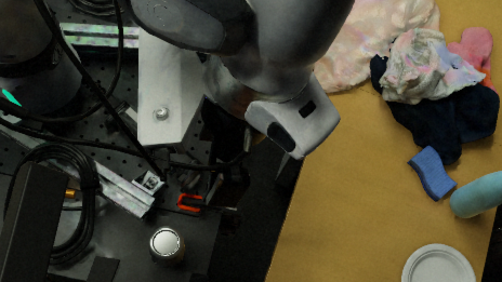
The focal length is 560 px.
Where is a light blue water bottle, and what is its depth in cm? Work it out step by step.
Position in the image: (486, 187)
Endpoints: (476, 179), (491, 208)
Size in pixels = sqrt((491 - 476)^2 + (208 - 179)^2) = 33 px
Physical size: about 6.6 cm
Distance from the camera = focal length * physical size / size in pixels = 560 * 6.6 / 33 = 112.0 cm
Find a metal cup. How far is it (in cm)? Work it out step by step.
Position in the image: (160, 251)
Endpoints: (148, 246), (184, 246)
Size in pixels = 184 - 148 = 36 px
Physical size: about 5.4 cm
Distance from the camera = focal length * physical size / size in pixels = 560 * 5.4 / 36 = 84.0 cm
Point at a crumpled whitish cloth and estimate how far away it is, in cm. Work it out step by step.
Position in the image: (408, 78)
Endpoints: (410, 29), (440, 99)
Size in pixels = sqrt((440 - 410)^2 + (99 - 29)^2) = 76 px
Physical size: about 16.4 cm
Distance from the camera = focal length * physical size / size in pixels = 560 * 16.4 / 76 = 120.8 cm
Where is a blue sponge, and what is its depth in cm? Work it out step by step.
Position in the image: (434, 165)
Endpoints: (418, 152), (445, 193)
Size in pixels = sqrt((445 - 418)^2 + (193 - 152)^2) = 49 px
Physical size: about 10.9 cm
Distance from the camera = focal length * physical size / size in pixels = 560 * 10.9 / 49 = 124.6 cm
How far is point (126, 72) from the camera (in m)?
0.968
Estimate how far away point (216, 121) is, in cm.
53.7
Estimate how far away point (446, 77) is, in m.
1.228
